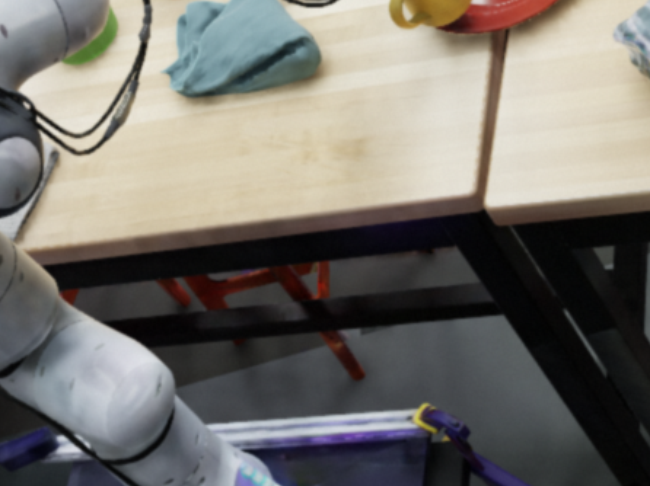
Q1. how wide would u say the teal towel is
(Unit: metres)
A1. Somewhere near 0.19 m.

